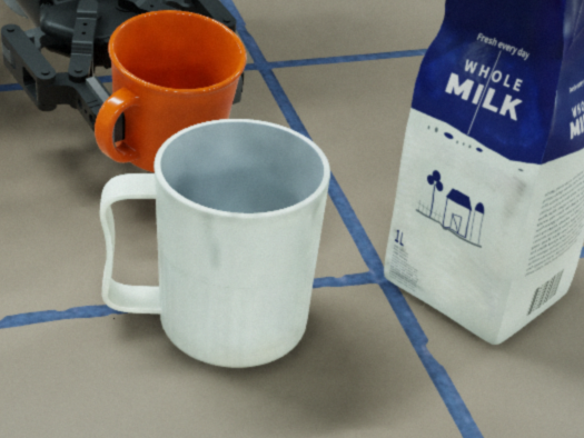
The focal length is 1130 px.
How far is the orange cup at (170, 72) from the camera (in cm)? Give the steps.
True span ≈ 9.5 cm
Edge pixels: (142, 168), (189, 12)
Span in the image = sqrt((189 - 142)^2 + (168 - 12)^2) = 163 px
Distance from the camera = focal length * true span / span in the image = 1130 * 9.5 / 163 = 65.9 cm
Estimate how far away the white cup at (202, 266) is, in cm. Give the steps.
True span ≈ 11.9 cm
Edge pixels: (188, 355), (226, 119)
Span in the image = sqrt((226 - 188)^2 + (355 - 119)^2) = 239 px
Distance from the camera = focal length * true span / span in the image = 1130 * 11.9 / 239 = 56.3 cm
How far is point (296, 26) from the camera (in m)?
0.871
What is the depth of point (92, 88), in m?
0.643
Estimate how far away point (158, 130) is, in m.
0.623
